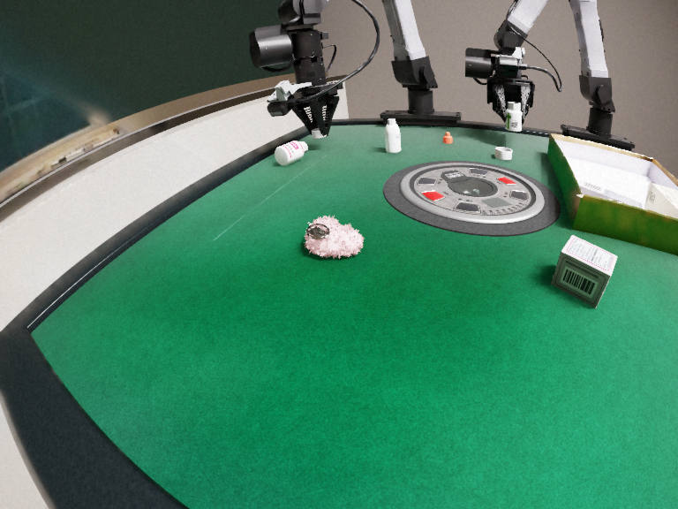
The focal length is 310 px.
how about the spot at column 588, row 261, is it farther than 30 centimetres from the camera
No.

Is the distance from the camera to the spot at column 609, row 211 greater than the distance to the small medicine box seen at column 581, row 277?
Yes.

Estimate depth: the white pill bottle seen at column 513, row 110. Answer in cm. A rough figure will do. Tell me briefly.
47 centimetres, roughly.

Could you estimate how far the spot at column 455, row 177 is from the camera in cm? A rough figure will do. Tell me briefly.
About 39 centimetres.

